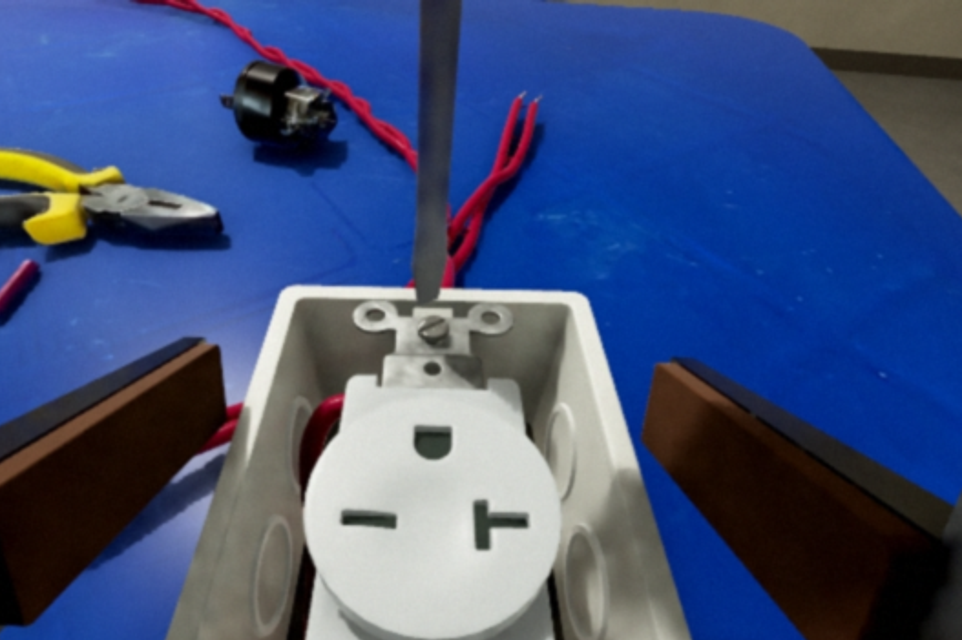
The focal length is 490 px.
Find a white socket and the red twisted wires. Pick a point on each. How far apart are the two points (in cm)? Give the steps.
White socket: pixel (439, 478), depth ~ 6.8 cm
Red twisted wires: pixel (481, 203), depth ~ 21.0 cm
Offset across the image ~ 8.9 cm
Depth offset = 21.0 - 6.8 = 14.2 cm
Distance = sqrt(offset across the image**2 + depth offset**2) = sqrt(8.9**2 + 14.2**2) = 16.8 cm
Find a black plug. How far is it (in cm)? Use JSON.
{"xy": [287, 119], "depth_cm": 23.4}
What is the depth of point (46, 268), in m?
0.186
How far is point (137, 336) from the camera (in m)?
0.162
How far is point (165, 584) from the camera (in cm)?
11.0
